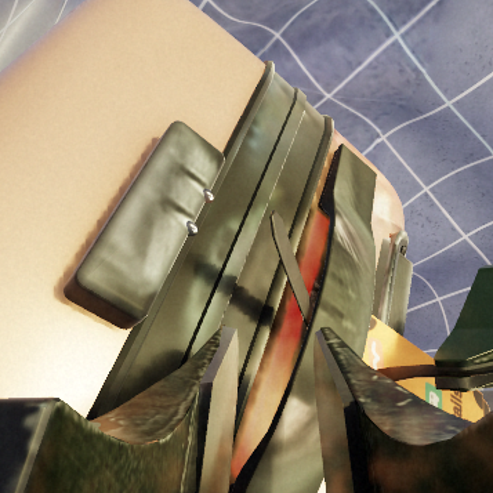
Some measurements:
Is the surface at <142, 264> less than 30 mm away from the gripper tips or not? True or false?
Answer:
False
